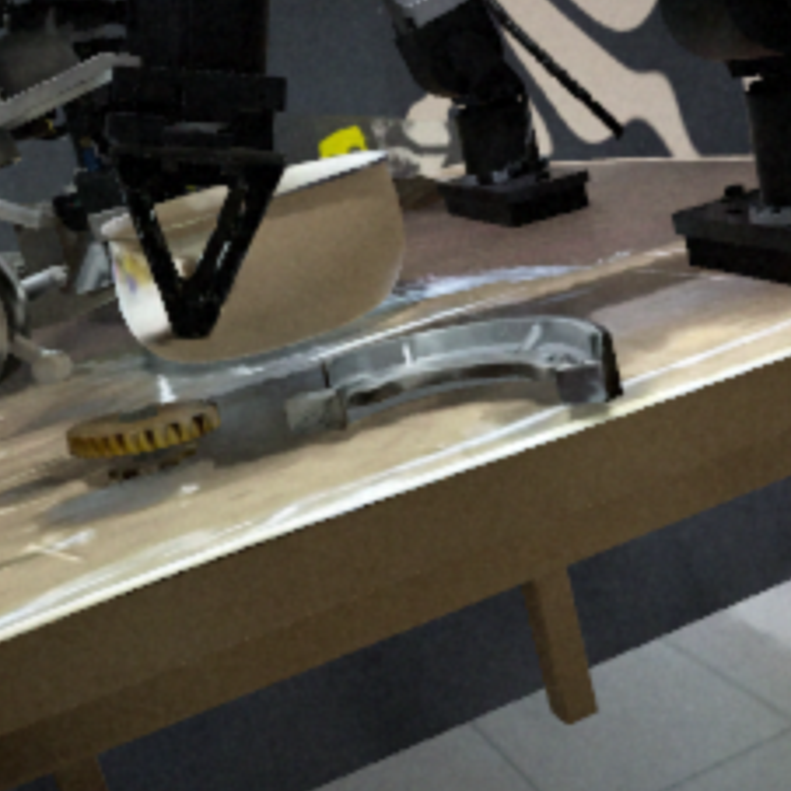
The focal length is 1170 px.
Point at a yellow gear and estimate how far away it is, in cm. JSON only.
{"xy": [134, 442], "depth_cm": 46.6}
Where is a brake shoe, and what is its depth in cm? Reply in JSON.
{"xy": [460, 355], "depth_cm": 47.7}
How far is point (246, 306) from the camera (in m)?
0.63
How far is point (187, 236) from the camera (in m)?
0.63
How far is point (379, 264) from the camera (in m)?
0.66
